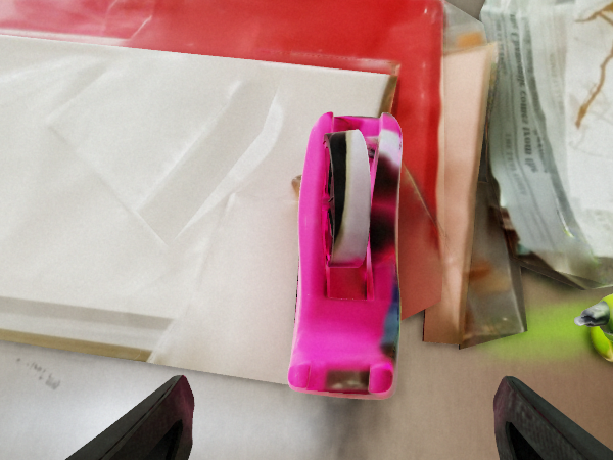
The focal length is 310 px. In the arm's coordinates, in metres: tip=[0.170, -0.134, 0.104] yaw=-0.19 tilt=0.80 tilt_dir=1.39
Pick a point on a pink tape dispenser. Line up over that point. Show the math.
Pink tape dispenser: pixel (336, 355)
Spot straight below the gripper: (341, 369)
Gap right in the picture ≈ -0.003 m
Gap up in the picture ≈ 0.007 m
Picture right, in the arm's axes = (cos(yaw), sin(yaw)) = (cos(-0.19), sin(-0.19)) = (0.982, -0.189)
Picture up, in the arm's axes = (-sin(yaw), cos(yaw)) = (0.189, 0.982)
Move = gap right × picture right + gap up × picture up = -0.003 × (0.982, -0.189) + 0.007 × (0.189, 0.982) = (-0.002, 0.007) m
New position = tip + move = (0.170, -0.134) + (-0.002, 0.007) = (0.168, -0.127) m
Length of the move = √((-0.002)² + 0.007²) = 0.007 m
Lined up before moving (within 0.02 m)? 0.007 < 0.02, so yes
